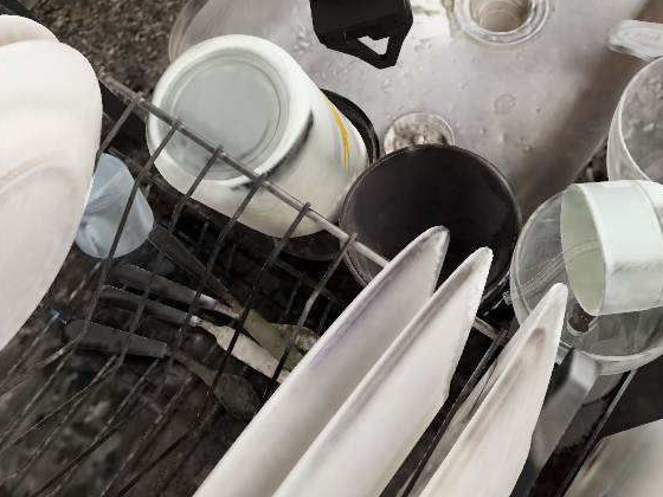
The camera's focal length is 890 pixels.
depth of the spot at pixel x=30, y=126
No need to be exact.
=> Around 37 cm
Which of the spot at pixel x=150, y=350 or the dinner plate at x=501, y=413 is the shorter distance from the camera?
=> The dinner plate at x=501, y=413
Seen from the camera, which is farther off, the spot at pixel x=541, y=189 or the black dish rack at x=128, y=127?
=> The spot at pixel x=541, y=189
